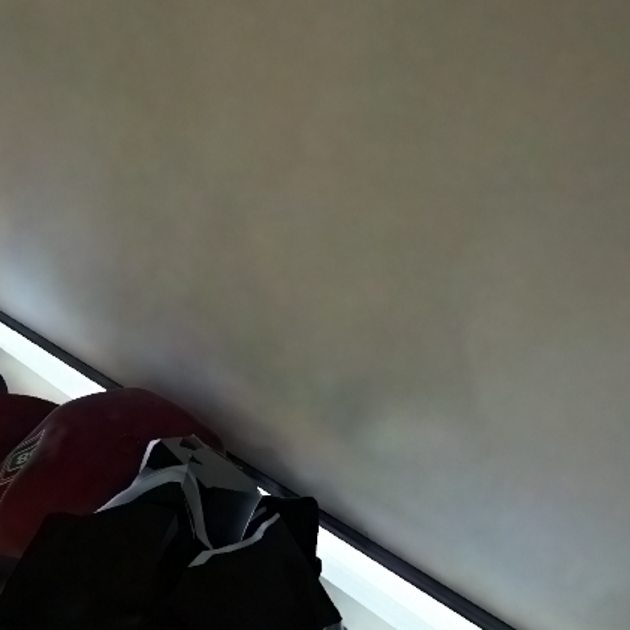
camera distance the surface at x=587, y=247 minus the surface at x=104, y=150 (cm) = -8
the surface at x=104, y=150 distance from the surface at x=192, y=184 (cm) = 8
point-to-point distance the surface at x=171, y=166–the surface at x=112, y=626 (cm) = 26
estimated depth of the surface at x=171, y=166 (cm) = 30
